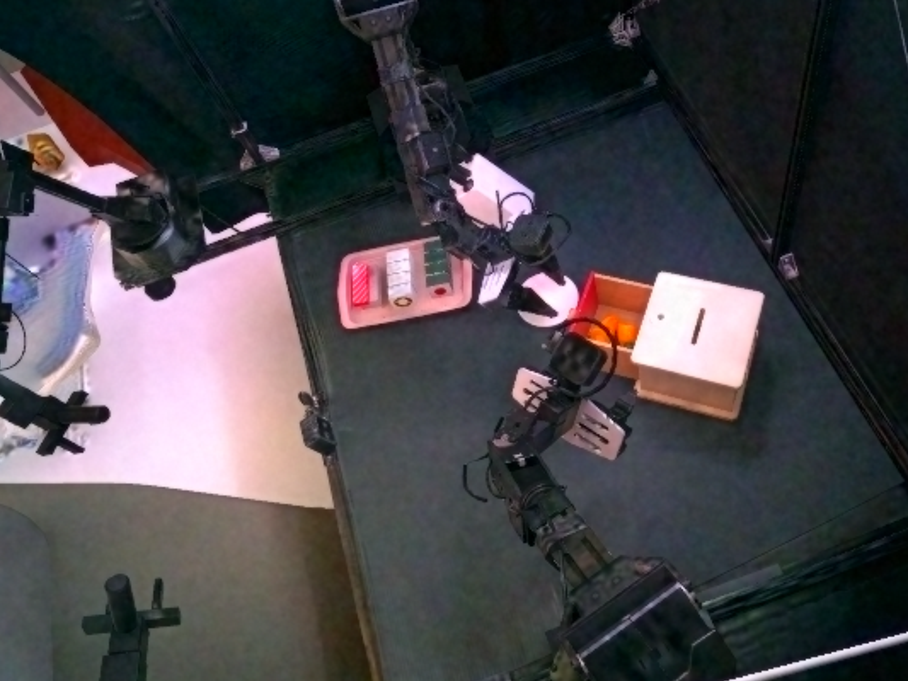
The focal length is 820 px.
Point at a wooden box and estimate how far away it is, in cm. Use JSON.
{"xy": [673, 341], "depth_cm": 112.3}
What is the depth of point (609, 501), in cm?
113.5
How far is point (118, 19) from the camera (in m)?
1.300
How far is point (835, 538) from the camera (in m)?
1.068
